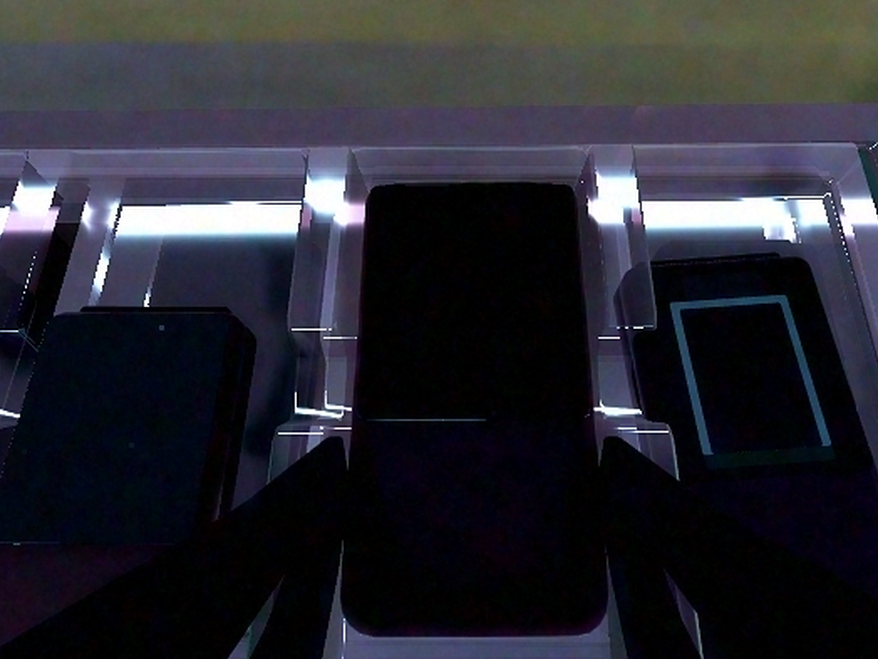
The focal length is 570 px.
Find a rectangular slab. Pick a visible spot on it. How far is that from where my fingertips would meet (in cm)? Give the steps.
Where the fingertips would meet: pixel (473, 460), depth ≈ 11.8 cm
Rectangular slab: pixel (468, 260), depth ≈ 13.1 cm
Ahead = object depth - fingertip depth = 13.1 - 11.8 = 1.3 cm
Right of the fingertips ≈ -0.1 cm
Down from the fingertips ≈ -4.4 cm
Distance = √(ahead² + right² + down²) = √(1.3² + (-0.1)² + (-4.4)²) = 4.6 cm
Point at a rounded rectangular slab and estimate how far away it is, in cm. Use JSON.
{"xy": [503, 562], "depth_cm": 11.1}
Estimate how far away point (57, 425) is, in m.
0.142
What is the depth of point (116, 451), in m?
0.140
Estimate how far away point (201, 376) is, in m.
0.146
